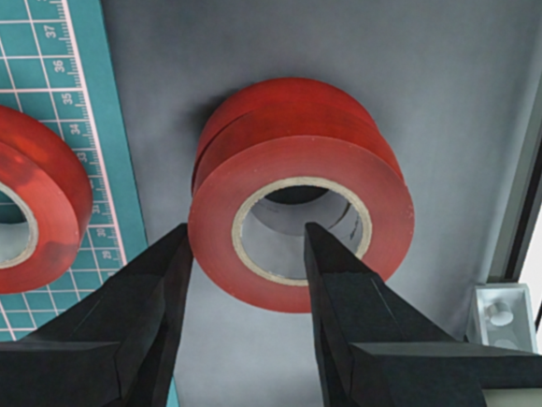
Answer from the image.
(1) gripper has to go right for point column 478, row 295?
Solution: Yes
(2) To line the hand up with point column 231, row 360, how far left or right, and how far up or down, in cm?
Solution: 1.0 left, 8.6 down
(3) How far must you still advance to be level with point column 277, row 238, in cm?
Solution: 1.5
